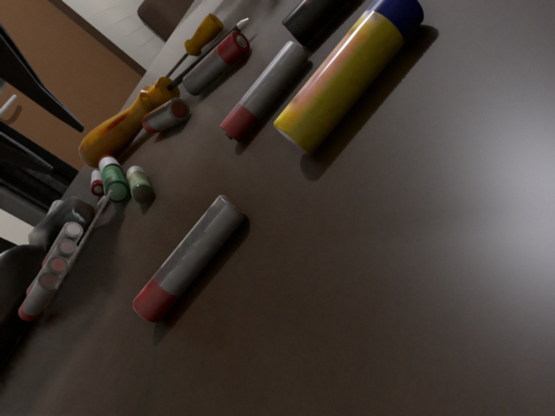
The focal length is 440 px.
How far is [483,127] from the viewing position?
85mm

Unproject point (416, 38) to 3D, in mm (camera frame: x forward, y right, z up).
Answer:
(123, 39, 47)

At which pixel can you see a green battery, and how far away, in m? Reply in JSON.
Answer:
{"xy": [111, 176], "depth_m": 0.269}

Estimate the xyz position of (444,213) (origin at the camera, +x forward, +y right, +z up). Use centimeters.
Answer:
(8.0, 3.0, -0.1)

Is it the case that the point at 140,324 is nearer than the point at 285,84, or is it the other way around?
the point at 140,324

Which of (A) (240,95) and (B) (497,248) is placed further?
(A) (240,95)

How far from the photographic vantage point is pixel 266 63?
0.706ft

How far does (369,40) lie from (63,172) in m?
0.764

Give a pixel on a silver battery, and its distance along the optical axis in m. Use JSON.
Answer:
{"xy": [167, 111], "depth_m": 0.263}

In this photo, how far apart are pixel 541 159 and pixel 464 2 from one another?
63 millimetres

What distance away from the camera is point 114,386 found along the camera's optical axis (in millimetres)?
136

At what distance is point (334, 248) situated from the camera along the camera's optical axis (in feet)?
0.317

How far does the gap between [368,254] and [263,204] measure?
5.1cm

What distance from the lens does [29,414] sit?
17.7 cm

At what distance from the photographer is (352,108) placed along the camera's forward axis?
12.6 cm

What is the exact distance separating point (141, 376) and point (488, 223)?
0.337ft

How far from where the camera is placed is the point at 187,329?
0.123 m

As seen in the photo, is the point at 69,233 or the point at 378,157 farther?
the point at 69,233

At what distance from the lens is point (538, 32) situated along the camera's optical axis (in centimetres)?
8.9
